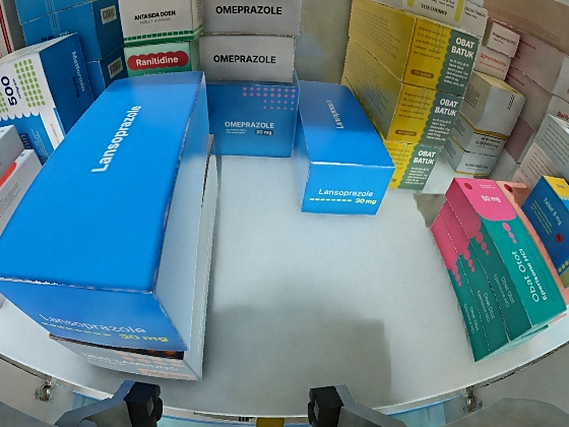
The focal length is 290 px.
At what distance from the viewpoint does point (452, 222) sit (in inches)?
8.95

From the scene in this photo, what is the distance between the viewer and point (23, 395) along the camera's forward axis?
0.811 feet

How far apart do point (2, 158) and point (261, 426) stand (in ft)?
1.578

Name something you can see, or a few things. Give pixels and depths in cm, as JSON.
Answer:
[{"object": "bright blue box", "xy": [339, 157], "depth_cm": 23.0}]

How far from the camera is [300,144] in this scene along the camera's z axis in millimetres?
273

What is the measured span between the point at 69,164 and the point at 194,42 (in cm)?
18.1

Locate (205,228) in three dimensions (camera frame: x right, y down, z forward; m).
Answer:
(-0.056, 0.011, 0.197)

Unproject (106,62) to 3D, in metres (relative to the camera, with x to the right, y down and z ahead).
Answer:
(-0.180, -0.156, 0.224)

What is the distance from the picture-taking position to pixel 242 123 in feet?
0.942

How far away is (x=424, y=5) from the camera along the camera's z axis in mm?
190

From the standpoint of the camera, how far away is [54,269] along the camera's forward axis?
70 millimetres

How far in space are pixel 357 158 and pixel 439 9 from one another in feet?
0.555

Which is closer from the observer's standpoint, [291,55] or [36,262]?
[36,262]

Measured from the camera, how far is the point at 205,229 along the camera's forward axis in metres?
0.197

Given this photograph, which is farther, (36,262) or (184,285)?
(184,285)

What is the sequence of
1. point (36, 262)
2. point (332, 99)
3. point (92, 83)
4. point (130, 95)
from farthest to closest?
point (332, 99) → point (92, 83) → point (130, 95) → point (36, 262)

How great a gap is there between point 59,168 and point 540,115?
451 millimetres

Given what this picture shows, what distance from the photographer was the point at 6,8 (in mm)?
140
